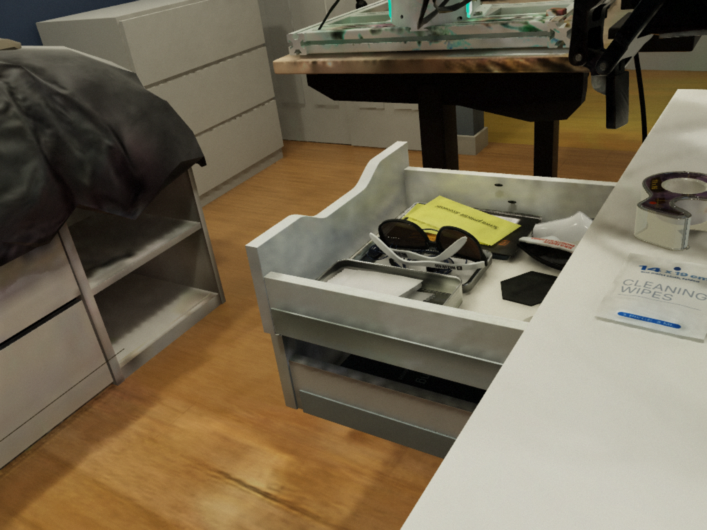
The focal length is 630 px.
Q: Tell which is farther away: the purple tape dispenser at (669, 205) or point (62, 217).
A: point (62, 217)
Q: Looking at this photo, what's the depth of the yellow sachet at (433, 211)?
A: 801 millimetres
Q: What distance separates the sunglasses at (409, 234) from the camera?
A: 729 millimetres
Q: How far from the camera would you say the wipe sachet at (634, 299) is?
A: 360 millimetres
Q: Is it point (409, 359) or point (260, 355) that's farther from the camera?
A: point (260, 355)
